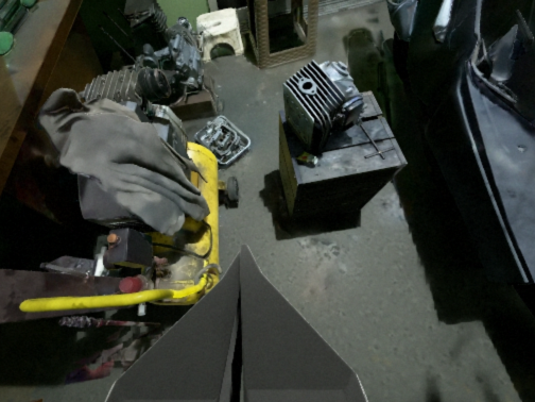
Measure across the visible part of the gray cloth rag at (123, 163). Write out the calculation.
True size ≈ 15.0 cm
Edges: (106, 189), (150, 123)
Apparent size = √((150 - 106)² + (189 - 123)²) = 79 px
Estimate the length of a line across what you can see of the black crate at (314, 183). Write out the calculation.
True size ≈ 38.1 cm
Edges: (279, 168), (396, 143)
Apparent size = √((396 - 279)² + (168 - 143)²) = 120 px
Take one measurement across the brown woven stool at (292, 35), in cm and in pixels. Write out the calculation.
True size ≈ 40.1 cm
Edges: (249, 35), (317, 35)
Apparent size = 317 - 249 = 68 px
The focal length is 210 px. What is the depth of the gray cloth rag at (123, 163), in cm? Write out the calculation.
Distance = focal length × true size / apparent size = 210 × 15.0 / 79 = 39.9 cm
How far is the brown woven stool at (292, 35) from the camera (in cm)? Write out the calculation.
Distance = focal length × true size / apparent size = 210 × 40.1 / 68 = 123.8 cm
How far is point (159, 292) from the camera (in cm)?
33.2
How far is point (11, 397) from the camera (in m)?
0.779
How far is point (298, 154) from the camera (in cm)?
59.1
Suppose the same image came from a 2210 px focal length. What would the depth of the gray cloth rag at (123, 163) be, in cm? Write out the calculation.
Distance = focal length × true size / apparent size = 2210 × 15.0 / 79 = 419.6 cm
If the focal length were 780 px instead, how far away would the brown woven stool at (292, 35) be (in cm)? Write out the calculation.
Distance = focal length × true size / apparent size = 780 × 40.1 / 68 = 460.0 cm
